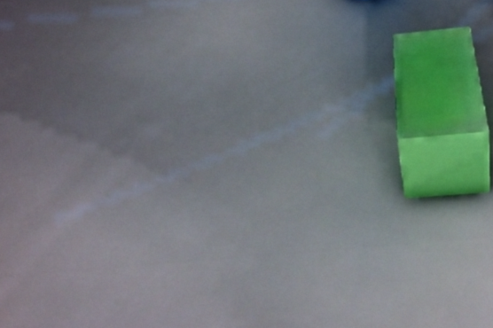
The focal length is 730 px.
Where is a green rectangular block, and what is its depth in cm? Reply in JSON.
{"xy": [425, 121], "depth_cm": 24.0}
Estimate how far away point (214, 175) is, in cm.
28.0
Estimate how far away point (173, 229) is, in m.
0.263
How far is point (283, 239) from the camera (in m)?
0.251
